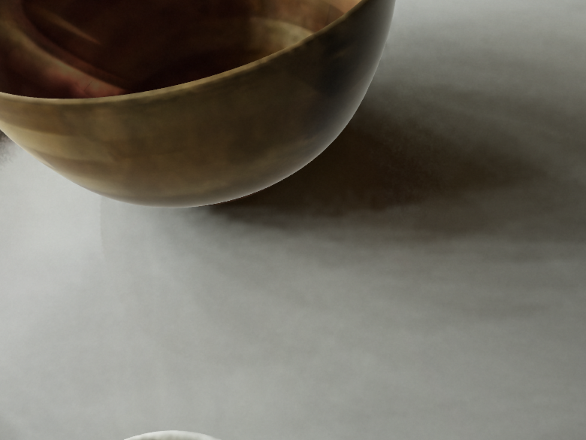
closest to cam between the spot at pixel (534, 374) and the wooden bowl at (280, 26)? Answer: The spot at pixel (534, 374)
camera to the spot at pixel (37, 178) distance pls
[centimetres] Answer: 42.6 centimetres
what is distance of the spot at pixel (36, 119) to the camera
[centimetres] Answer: 24.5 centimetres
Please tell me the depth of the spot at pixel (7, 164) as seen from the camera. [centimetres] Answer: 44.4 centimetres
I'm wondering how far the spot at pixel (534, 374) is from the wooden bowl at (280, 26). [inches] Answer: 14.0 inches
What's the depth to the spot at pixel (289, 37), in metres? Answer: 0.461 metres
